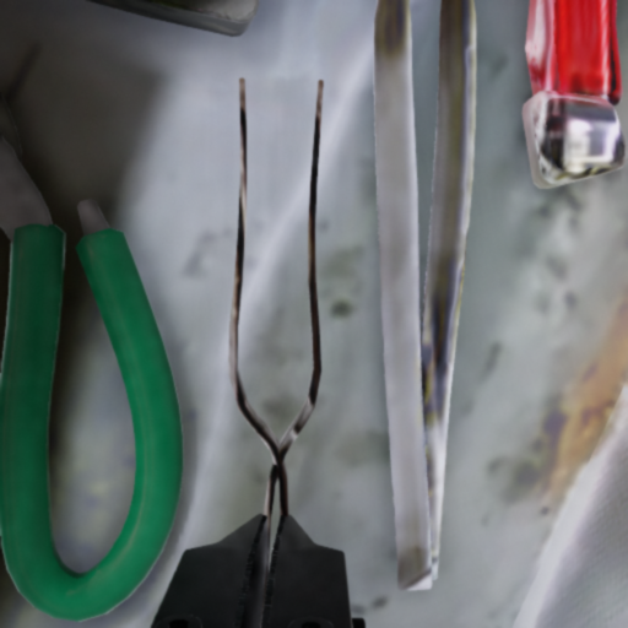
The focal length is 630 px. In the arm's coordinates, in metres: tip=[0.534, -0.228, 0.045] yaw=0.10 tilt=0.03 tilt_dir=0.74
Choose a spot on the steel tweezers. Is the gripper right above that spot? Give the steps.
Steel tweezers: at (415, 355)
Where the gripper would land: (278, 492)
Gap right in the picture ≈ 0.035 m
Gap up in the picture ≈ 0.039 m
Picture right, in the arm's axes = (cos(yaw), sin(yaw)) = (cos(0.10), sin(0.10)) = (0.995, 0.100)
Picture up, in the arm's axes = (-sin(yaw), cos(yaw)) = (-0.100, 0.995)
Move = gap right × picture right + gap up × picture up = 0.035 × (0.995, 0.100) + 0.039 × (-0.100, 0.995) = (0.031, 0.042) m
Goal = tip + move = (0.534, -0.228) + (0.031, 0.042) = (0.565, -0.186) m
Length of the move = √(0.031² + 0.042²) = 0.052 m
Lined up (within 0.02 m)? 0.052 ≥ 0.02, so no
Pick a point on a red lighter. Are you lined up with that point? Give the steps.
Red lighter: at (589, 131)
Where the gripper would land: (278, 492)
Gap right in the picture ≈ 0.079 m
Gap up in the picture ≈ 0.096 m
Picture right, in the arm's axes = (cos(yaw), sin(yaw)) = (cos(0.10), sin(0.10)) = (0.995, 0.100)
Picture up, in the arm's axes = (-sin(yaw), cos(yaw)) = (-0.100, 0.995)
Move = gap right × picture right + gap up × picture up = 0.079 × (0.995, 0.100) + 0.096 × (-0.100, 0.995) = (0.069, 0.103) m
Goal = tip + move = (0.534, -0.228) + (0.069, 0.103) = (0.603, -0.125) m
Length of the move = √(0.069² + 0.103²) = 0.124 m
Lined up (within 0.02 m)? 0.124 ≥ 0.02, so no
